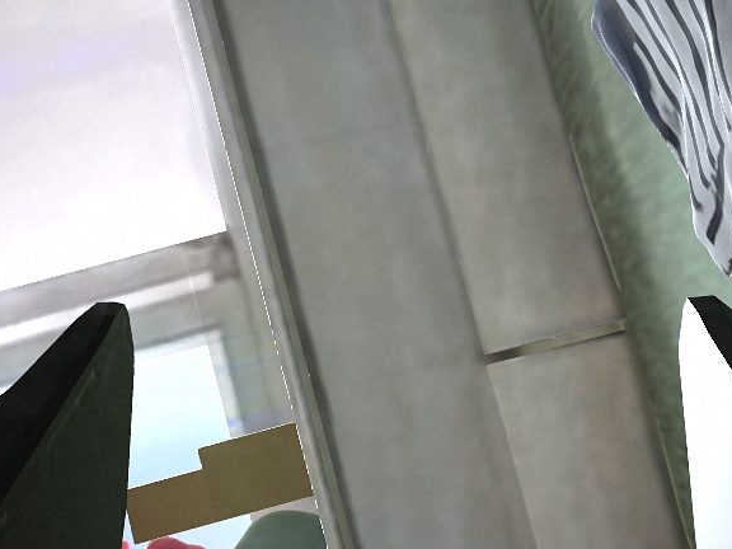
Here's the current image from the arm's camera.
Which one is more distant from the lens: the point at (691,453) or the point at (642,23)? point at (642,23)
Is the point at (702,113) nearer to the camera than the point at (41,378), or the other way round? point at (41,378)
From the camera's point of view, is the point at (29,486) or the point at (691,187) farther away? point at (691,187)
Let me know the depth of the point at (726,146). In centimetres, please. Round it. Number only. 65
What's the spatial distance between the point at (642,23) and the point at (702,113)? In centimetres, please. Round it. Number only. 11
